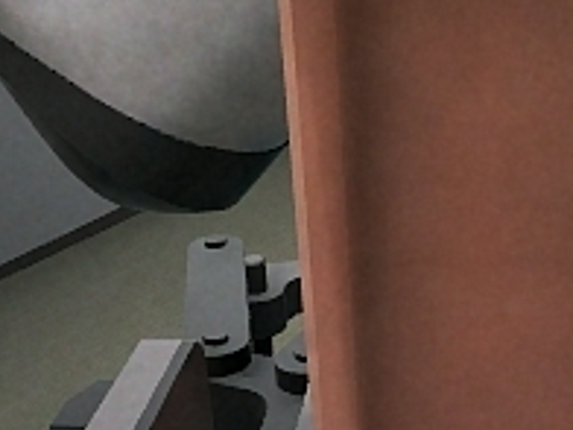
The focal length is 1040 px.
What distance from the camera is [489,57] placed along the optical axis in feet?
0.421

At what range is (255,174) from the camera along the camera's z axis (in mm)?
400

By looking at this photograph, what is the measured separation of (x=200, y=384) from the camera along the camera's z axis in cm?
13.1

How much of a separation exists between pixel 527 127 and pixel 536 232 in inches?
0.57

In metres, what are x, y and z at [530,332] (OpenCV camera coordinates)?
(0.034, 0.016, 0.140)

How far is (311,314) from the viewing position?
12.0 cm

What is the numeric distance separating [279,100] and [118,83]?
0.174 feet

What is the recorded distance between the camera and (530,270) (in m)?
0.137

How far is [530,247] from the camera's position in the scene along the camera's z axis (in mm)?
136

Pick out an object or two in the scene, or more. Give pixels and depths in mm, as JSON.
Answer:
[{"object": "toothbrush case", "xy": [442, 89], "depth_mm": 131}]

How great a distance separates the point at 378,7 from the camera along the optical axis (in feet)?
0.422

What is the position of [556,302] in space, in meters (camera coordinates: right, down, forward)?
(0.037, 0.012, 0.138)

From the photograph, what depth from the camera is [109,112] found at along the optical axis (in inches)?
14.39

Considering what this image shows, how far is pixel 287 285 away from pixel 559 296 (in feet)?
0.341
